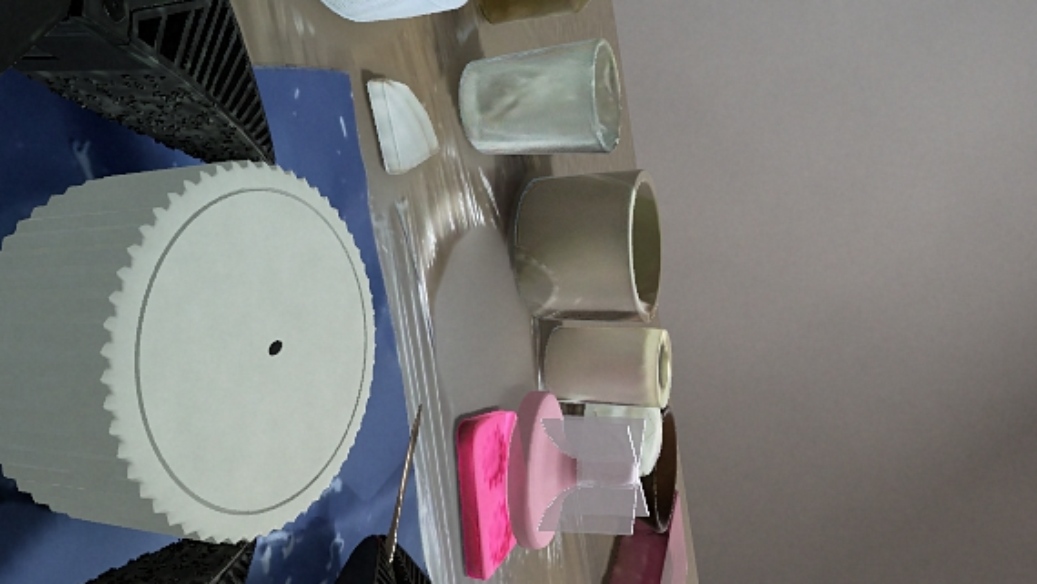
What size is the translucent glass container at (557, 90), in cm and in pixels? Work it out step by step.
Real span: about 8.6 cm
Edge pixels: (458, 96), (619, 96)
Span in pixels = 619 - 458 = 161 px
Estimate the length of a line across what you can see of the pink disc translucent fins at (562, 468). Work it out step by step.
Real span: about 7.6 cm
Edge pixels: (507, 471), (638, 466)
Span in pixels = sqrt((638 - 507)^2 + (471 - 466)^2) = 131 px
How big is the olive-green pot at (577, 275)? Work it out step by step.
Real span: about 9.2 cm
Edge pixels: (588, 172), (588, 321)
Span in pixels = 321 - 172 = 149 px
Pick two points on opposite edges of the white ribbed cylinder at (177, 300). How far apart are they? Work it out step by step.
Real span: about 7.6 cm
Edge pixels: (137, 529), (202, 164)
Span in pixels = sqrt((202 - 137)^2 + (529 - 164)^2) = 371 px
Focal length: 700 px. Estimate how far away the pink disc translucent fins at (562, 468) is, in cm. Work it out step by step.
Distance from the camera = focal length * real span / span in pixels = 700 * 7.6 / 131 = 40.6 cm
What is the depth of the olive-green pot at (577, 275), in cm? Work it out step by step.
Distance from the camera = focal length * real span / span in pixels = 700 * 9.2 / 149 = 43.2 cm
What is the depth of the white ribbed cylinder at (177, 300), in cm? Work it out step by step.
Distance from the camera = focal length * real span / span in pixels = 700 * 7.6 / 371 = 14.3 cm
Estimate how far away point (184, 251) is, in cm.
14.2
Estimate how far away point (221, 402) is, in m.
0.151
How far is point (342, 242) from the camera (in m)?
0.193
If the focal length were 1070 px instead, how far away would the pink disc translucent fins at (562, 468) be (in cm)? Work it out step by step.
Distance from the camera = focal length * real span / span in pixels = 1070 * 7.6 / 131 = 62.1 cm
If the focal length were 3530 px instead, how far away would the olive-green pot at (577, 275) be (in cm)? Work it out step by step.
Distance from the camera = focal length * real span / span in pixels = 3530 * 9.2 / 149 = 218.0 cm
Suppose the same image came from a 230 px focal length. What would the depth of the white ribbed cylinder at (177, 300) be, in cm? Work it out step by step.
Distance from the camera = focal length * real span / span in pixels = 230 * 7.6 / 371 = 4.7 cm
